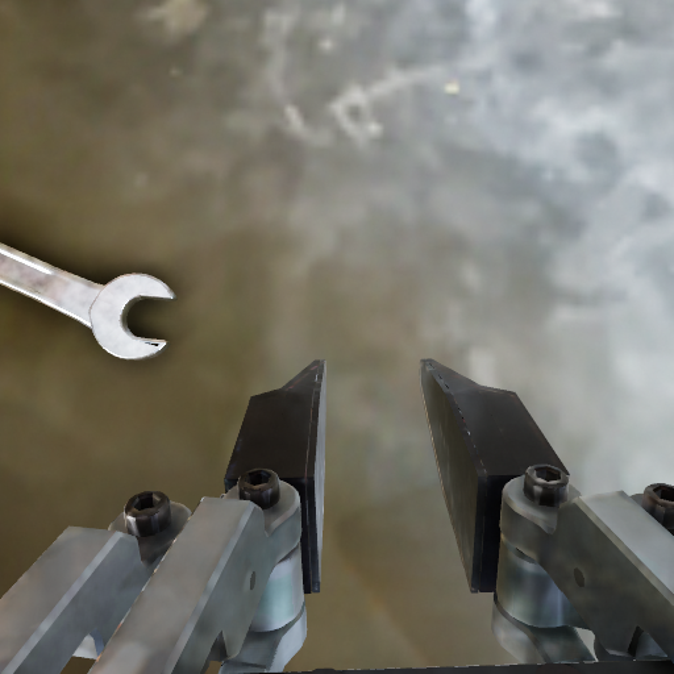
Query: i need the depth for the point at (485, 579)
Tell me briefly.
Result: The depth is 3.3 in.
Query: ok so the silver open end wrench @ (108, 320) and the point at (533, 564), which one is further away from the camera in this shot
Tell me briefly.
Result: My answer is the silver open end wrench @ (108, 320).
Query: Find the distance between the point at (154, 495) and the camera. Tell me briefly.
Result: Looks like 2.7 in.
Query: camera to the point at (474, 449) distance pls
Tell me briefly.
Result: Close to 3.4 in.
Query: How much distance separates the camera from the point at (119, 616)? Tell me briefly.
Result: Depth: 2.2 in.
Query: Under 5.8 in from the camera, the point at (295, 586)? (Y/N)
Result: Y.
